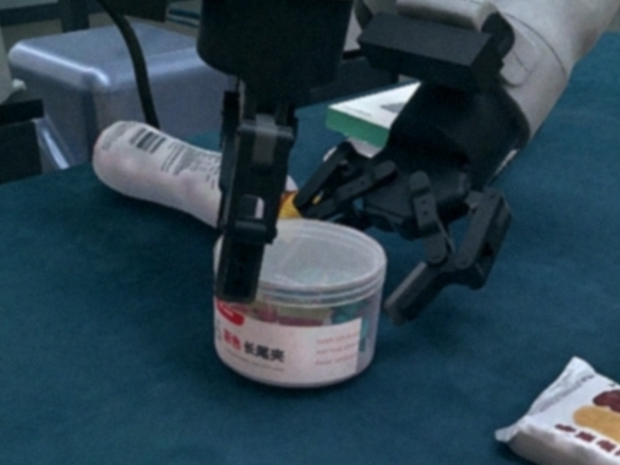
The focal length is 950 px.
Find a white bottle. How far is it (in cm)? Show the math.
Location: (142, 165)
Edges: (150, 200), (173, 137)
Size in the image = √((173 - 150)² + (200 - 137)²) = 67 px
Physical size ≈ 5.4 cm
Depth = focal length × physical size / size in the image = 950 × 5.4 / 67 = 76.6 cm
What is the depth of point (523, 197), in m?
0.83
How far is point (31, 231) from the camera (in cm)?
73.4
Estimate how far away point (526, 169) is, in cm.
89.8
